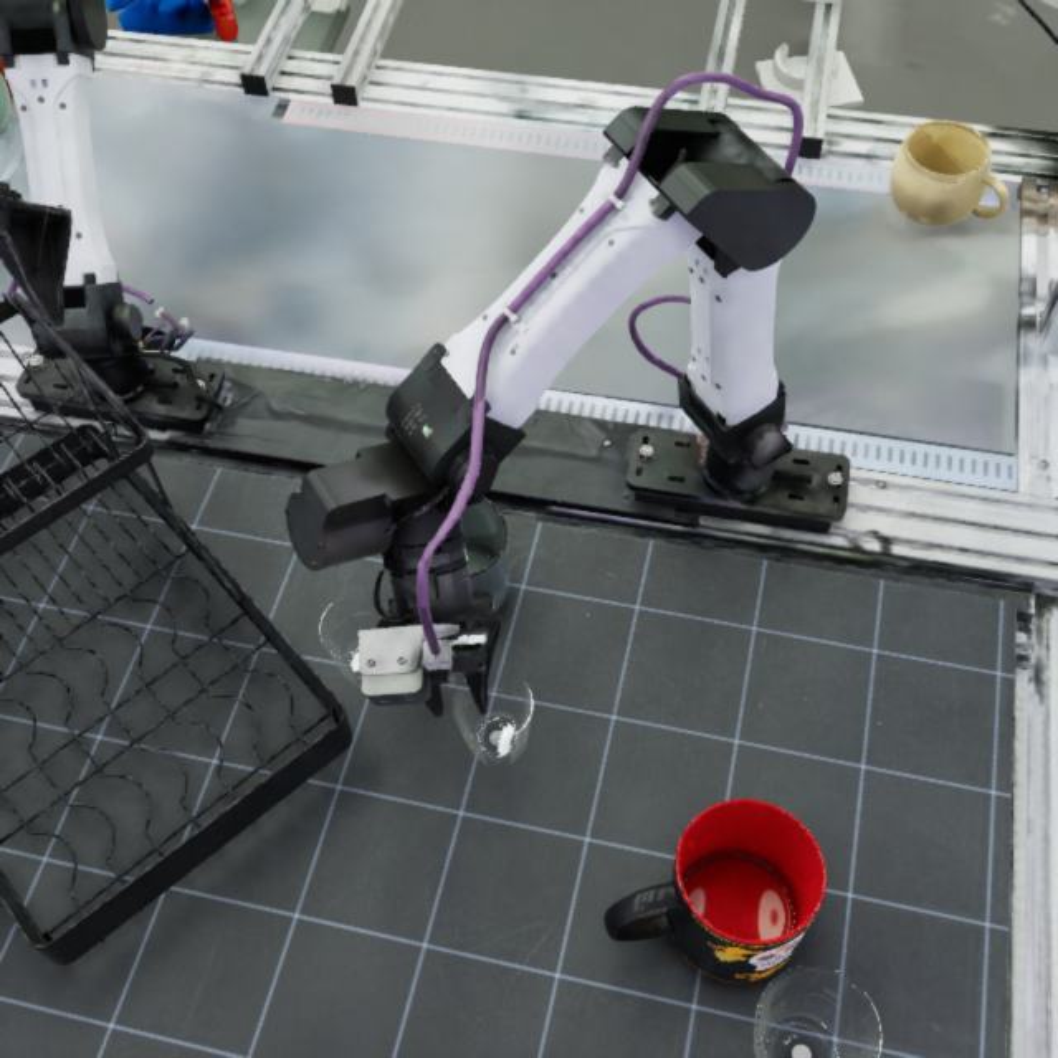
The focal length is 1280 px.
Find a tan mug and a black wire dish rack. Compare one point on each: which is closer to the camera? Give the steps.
Tan mug: at (931, 157), depth ≈ 138.9 cm
Black wire dish rack: at (164, 875), depth ≈ 96.5 cm
Depths: 96.5 < 138.9
Closer: black wire dish rack
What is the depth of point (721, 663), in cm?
110.1
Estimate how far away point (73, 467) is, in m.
1.205
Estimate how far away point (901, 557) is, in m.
1.155
